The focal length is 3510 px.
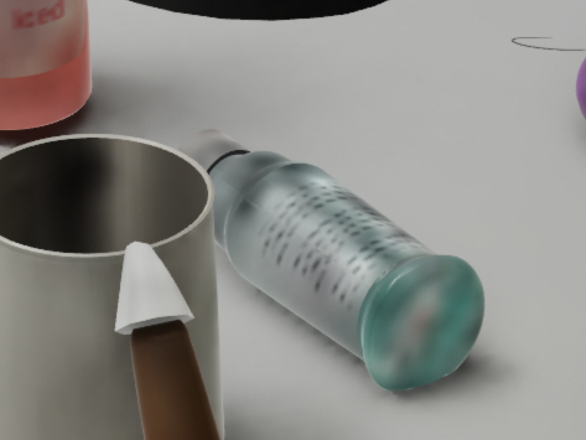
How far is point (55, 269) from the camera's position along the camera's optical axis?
999 millimetres

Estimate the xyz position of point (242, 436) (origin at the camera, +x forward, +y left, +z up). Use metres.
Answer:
(1.079, 0.016, -0.067)

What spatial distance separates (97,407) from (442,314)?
0.435 feet

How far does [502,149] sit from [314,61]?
0.307 ft

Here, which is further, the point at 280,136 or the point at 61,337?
the point at 280,136

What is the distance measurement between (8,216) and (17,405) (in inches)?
2.52

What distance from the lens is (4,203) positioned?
1055 millimetres

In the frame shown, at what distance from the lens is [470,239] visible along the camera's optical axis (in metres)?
1.185

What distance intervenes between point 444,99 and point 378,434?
22.2cm

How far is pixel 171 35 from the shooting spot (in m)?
1.314

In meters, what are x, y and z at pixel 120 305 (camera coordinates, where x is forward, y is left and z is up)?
(0.980, 0.048, -0.024)

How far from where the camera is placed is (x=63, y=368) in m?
1.014

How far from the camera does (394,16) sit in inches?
52.35

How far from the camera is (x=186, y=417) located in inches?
38.40

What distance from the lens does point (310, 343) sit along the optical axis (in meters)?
1.126
